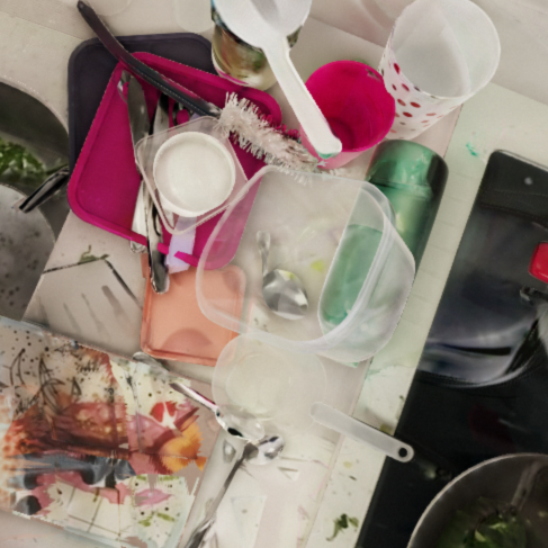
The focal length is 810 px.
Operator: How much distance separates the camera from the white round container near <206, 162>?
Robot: 70.8cm
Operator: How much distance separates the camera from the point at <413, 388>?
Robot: 74.2cm
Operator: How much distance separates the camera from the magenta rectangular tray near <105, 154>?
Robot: 75.2cm
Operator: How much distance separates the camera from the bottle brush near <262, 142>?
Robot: 74.9cm
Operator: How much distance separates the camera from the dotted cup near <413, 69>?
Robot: 78.4cm
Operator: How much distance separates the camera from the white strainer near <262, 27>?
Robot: 67.2cm
